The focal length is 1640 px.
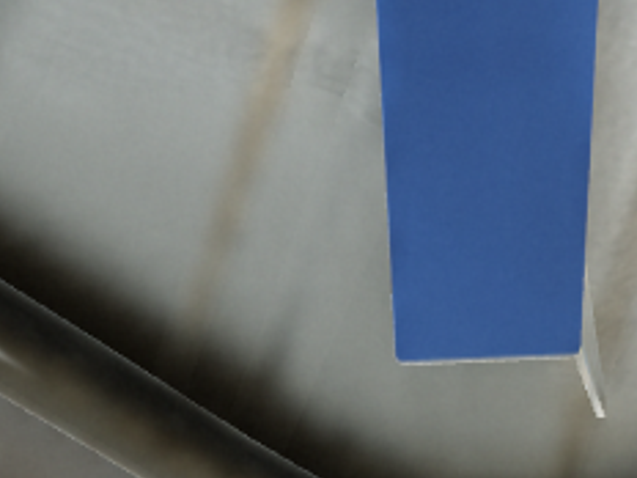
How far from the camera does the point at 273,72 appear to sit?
195 mm

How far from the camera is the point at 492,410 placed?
0.23 meters

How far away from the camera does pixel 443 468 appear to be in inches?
9.50

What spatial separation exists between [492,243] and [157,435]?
8.6 cm

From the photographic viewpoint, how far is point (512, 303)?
154 millimetres

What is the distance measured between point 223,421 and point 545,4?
11.5 cm

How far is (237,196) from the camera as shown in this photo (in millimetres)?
209

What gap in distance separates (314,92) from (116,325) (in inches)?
1.90

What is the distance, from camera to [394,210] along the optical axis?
0.15m

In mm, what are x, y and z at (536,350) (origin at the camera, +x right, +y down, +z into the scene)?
(21, 11, 159)

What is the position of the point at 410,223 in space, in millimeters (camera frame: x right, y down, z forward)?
(8, -1, 148)

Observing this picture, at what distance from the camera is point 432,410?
233 millimetres

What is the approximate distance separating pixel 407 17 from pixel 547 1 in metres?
0.01

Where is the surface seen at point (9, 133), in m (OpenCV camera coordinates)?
(-0.037, -0.013, 0.203)

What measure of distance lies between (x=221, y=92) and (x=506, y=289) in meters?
0.06

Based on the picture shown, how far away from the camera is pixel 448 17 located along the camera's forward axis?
0.436 feet

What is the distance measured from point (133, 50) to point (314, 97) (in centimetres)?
2.2

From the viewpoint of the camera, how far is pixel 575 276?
0.498 ft
